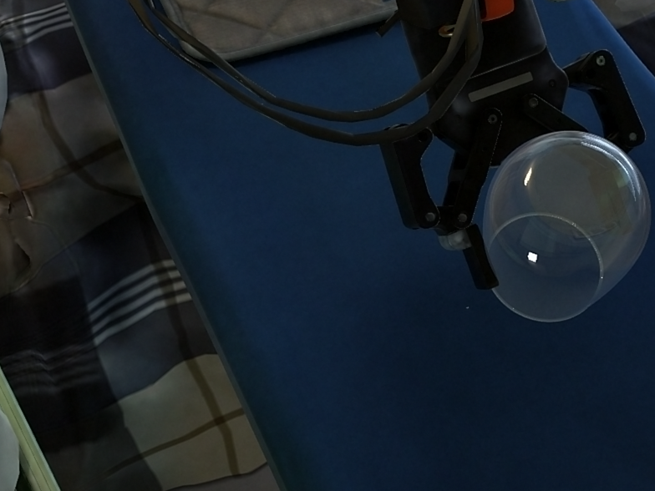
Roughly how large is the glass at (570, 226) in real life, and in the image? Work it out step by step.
True size ≈ 9.0 cm
Edges: (482, 226), (649, 226)
Size in pixels = 649 − 482 = 167 px
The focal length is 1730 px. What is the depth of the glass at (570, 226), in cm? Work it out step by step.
Distance = focal length × true size / size in pixels = 1730 × 9.0 / 167 = 93.2 cm
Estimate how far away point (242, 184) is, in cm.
114.4
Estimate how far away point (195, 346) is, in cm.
151.5
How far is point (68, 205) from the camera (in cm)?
145.2
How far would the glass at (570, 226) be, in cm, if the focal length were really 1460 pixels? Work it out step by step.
Distance = focal length × true size / size in pixels = 1460 × 9.0 / 167 = 78.7 cm
